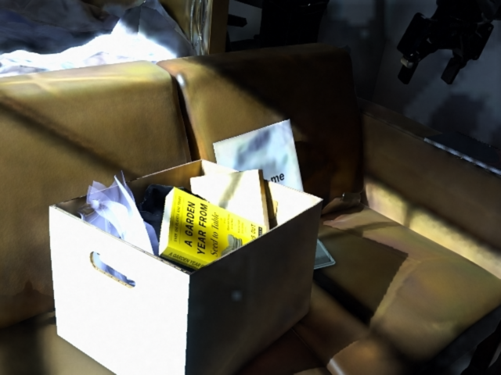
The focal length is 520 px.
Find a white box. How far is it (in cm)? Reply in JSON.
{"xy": [163, 339], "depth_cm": 77.6}
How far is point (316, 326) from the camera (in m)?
1.052
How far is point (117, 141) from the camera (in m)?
1.042
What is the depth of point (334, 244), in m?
1.283
